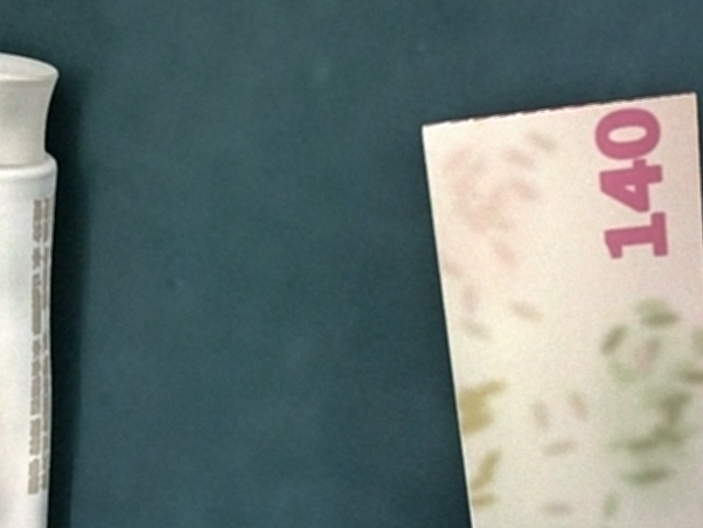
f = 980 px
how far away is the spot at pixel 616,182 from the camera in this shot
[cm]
21.8cm

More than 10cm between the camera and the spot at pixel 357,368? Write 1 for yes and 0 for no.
1

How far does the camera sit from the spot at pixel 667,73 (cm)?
24.2cm

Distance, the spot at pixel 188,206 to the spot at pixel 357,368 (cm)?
6.4cm

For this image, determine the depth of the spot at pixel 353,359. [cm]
27.0cm

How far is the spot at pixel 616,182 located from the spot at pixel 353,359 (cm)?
9.0cm

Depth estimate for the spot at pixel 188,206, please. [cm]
26.5cm

